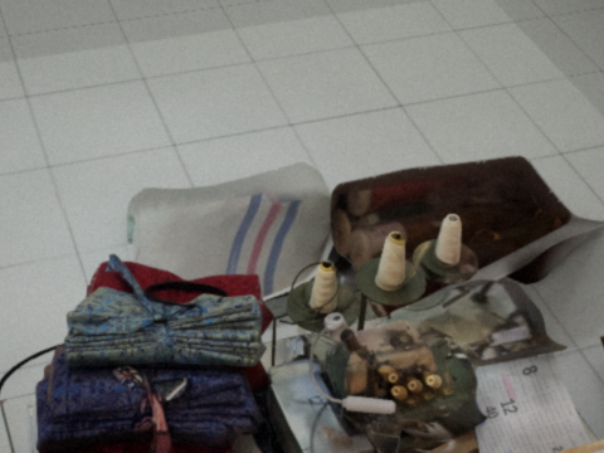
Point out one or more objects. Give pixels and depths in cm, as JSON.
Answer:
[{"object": "sewing machine", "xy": [347, 394], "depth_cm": 172.4}]

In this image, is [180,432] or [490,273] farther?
[490,273]

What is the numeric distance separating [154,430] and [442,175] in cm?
151.8

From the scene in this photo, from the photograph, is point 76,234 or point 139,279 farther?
point 76,234

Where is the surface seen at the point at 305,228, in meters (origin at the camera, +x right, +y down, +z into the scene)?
(0.008, 0.005, 3.002)

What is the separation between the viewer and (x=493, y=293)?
2.078 meters

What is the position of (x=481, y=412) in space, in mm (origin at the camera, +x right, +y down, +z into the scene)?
(295, 305, 1868)

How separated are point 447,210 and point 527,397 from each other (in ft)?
3.195

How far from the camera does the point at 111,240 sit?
10.606ft

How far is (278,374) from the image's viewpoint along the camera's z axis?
184.3 cm

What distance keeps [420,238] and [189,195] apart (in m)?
0.658

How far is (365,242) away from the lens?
280.7 centimetres

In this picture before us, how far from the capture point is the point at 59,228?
3263 mm

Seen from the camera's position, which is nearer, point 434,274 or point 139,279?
point 139,279

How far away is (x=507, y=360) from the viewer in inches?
79.48

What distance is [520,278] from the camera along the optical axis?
125.56 inches

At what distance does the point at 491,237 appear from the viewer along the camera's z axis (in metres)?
2.795

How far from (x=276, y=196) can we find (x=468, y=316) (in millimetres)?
1062
